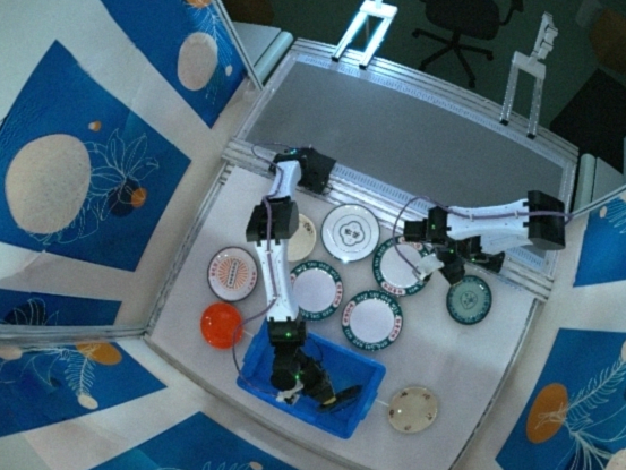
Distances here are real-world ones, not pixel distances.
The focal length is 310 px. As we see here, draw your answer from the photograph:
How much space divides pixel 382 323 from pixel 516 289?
451mm

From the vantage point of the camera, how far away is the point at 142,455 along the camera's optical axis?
48.0 centimetres

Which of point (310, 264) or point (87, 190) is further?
point (310, 264)

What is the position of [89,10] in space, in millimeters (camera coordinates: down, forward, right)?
(-449, 402, -449)

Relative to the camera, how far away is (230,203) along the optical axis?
1046 mm

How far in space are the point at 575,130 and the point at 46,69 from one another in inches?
85.79

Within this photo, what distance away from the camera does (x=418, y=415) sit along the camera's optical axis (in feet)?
2.651

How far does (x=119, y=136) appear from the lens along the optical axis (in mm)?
652

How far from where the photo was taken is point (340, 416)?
0.844 metres

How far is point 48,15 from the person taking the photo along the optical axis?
32.7cm

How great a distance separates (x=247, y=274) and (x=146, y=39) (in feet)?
2.432

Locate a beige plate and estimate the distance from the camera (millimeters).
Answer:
(410,402), 821 millimeters

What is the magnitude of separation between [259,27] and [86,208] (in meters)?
1.105

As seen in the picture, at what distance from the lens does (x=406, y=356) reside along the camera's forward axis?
0.859 meters

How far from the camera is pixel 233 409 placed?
0.901 metres

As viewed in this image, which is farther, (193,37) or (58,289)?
(193,37)

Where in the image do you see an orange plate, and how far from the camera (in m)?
[222,327], 0.956 m

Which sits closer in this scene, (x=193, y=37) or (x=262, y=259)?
(x=262, y=259)

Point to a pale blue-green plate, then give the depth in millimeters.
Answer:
(460, 298), 861 millimeters

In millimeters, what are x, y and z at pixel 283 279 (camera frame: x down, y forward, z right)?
(90, 632, -60)

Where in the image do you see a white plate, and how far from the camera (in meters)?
(354, 236), 0.950 meters
